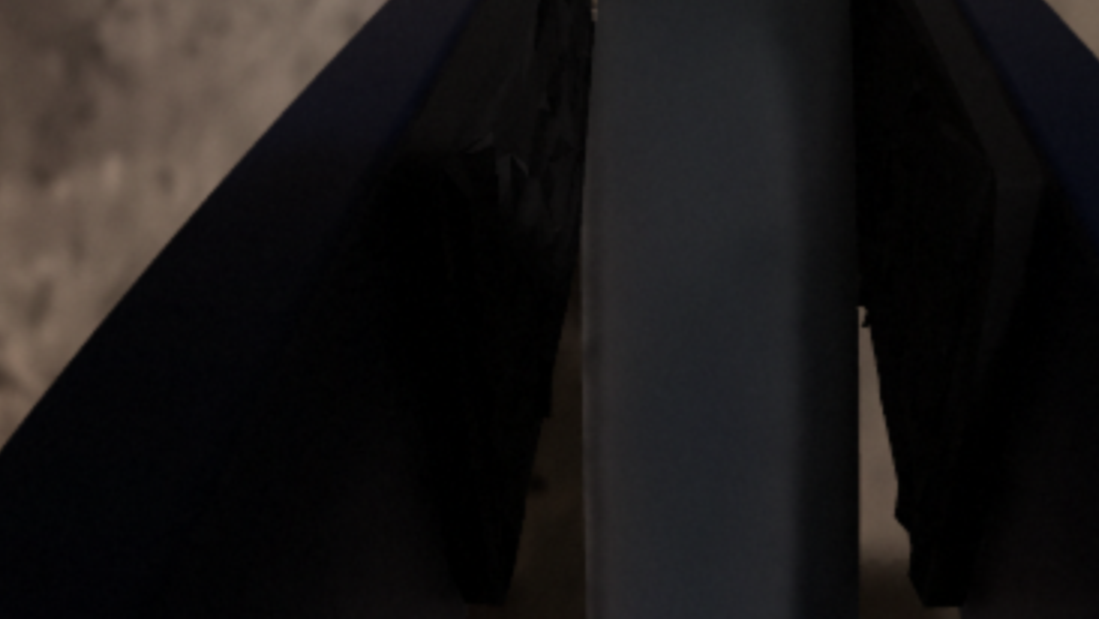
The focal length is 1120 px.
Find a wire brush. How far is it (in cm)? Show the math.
Position in the image: (761, 256)
Opposite edges: (582, 488), (858, 488)
Apparent size = 858 - 582 = 276 px
True size ≈ 1.9 cm
Depth = focal length · true size / apparent size = 1120 · 1.9 / 276 = 7.7 cm
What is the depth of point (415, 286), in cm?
4.3
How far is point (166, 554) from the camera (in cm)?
2.3
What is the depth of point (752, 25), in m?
0.080
